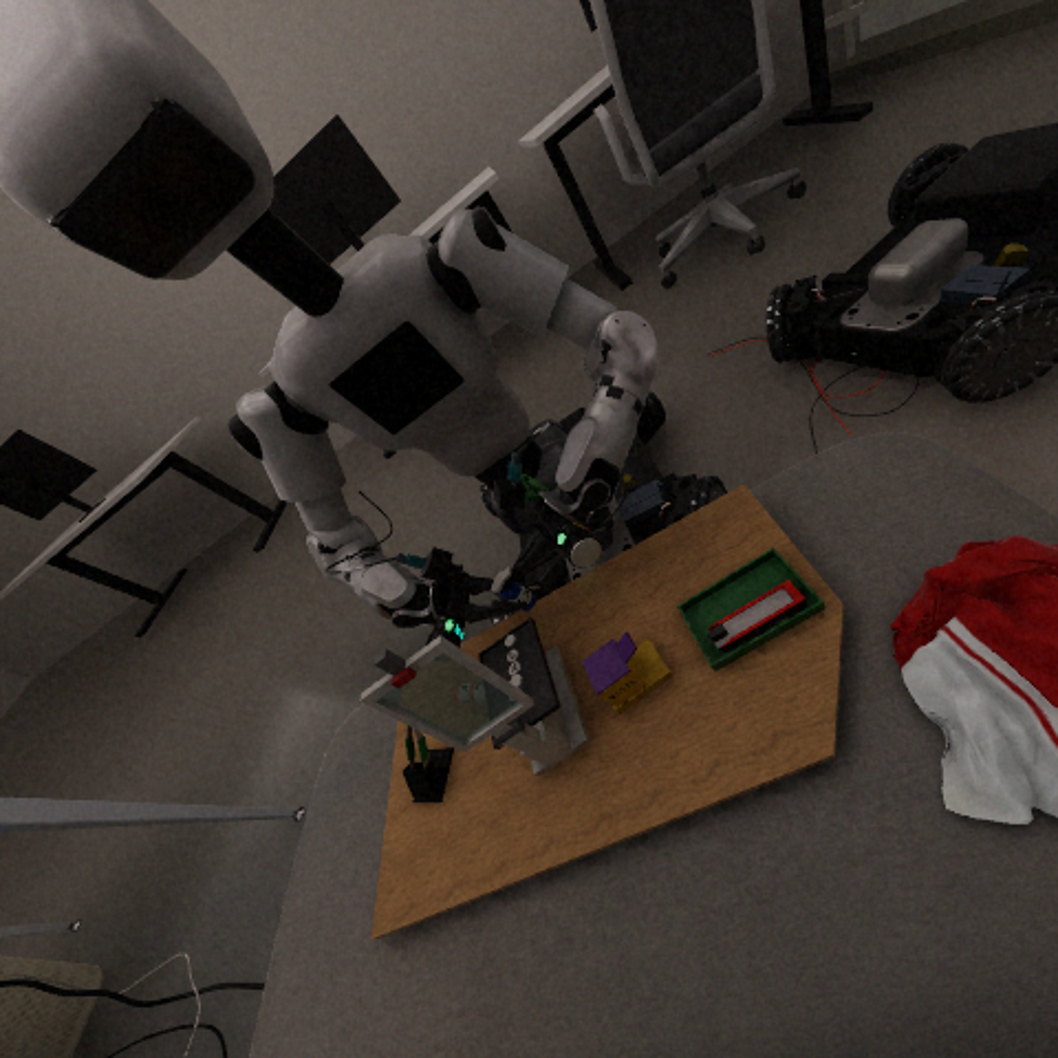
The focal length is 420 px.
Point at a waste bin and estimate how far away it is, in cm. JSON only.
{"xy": [616, 684], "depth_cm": 43.9}
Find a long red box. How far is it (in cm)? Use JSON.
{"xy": [794, 605], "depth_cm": 42.7}
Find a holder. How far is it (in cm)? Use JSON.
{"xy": [428, 783], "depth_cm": 52.1}
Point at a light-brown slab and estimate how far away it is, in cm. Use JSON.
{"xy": [483, 847], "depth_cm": 46.5}
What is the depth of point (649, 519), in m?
0.98
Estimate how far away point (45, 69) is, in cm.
26.3
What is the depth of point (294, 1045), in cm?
47.9
